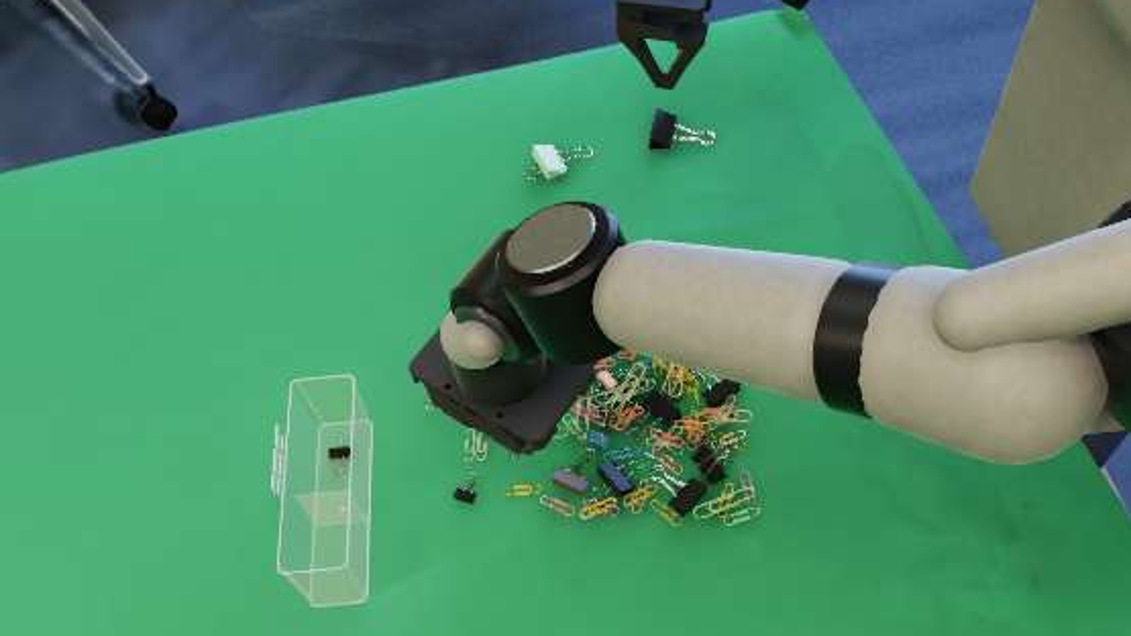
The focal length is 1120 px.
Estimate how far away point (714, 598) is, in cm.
77.3
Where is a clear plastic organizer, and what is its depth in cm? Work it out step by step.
Position in the image: (304, 480)
Opposite edges: (317, 607), (324, 377)
Size in the image = √((324 − 317)² + (607 − 377)²) = 230 px
Physical size ≈ 16.1 cm
Distance from the camera = focal length × physical size ÷ size in the image = 1120 × 16.1 ÷ 230 = 78.4 cm
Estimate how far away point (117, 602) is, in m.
0.776
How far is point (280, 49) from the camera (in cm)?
210.7
